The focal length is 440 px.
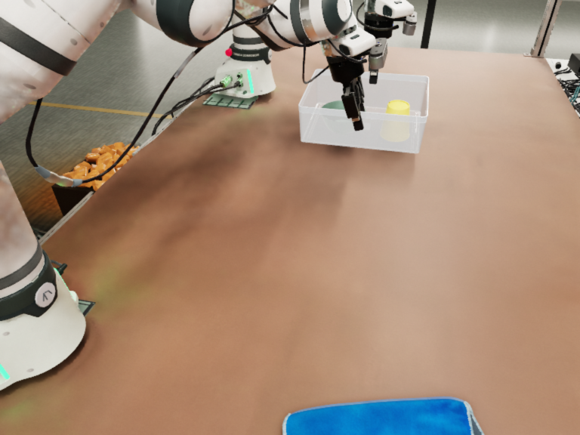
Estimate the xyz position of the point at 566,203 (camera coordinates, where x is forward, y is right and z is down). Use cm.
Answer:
(98.9, 61.8, -3.1)

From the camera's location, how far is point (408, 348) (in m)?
0.687

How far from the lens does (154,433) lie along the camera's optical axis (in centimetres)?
58.4

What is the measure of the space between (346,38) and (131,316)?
2.257 feet

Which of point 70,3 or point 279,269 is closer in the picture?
point 70,3

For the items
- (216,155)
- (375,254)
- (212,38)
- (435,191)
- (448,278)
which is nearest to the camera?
(212,38)

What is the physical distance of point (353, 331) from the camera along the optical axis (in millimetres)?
713

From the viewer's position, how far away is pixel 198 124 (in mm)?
1330

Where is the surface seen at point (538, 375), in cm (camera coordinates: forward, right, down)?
(64.7, 36.4, 23.2)

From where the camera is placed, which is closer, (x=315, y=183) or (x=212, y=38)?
(x=212, y=38)

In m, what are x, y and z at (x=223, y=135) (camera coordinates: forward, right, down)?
(1.273, -0.190, -0.236)

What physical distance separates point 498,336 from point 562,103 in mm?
1073

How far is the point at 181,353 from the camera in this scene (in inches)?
26.89

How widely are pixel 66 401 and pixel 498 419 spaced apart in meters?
0.597

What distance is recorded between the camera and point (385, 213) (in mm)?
967

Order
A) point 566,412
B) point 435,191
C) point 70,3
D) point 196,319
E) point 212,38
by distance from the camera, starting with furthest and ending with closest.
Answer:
point 435,191
point 196,319
point 566,412
point 212,38
point 70,3

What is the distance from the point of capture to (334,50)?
3.099 feet

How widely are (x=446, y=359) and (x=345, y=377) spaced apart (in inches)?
6.25

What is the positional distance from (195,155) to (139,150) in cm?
18.0

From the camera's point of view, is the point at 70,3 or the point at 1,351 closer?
the point at 70,3

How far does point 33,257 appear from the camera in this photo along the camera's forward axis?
0.573 metres

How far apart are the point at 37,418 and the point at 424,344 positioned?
0.568 meters

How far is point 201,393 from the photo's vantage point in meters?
0.630
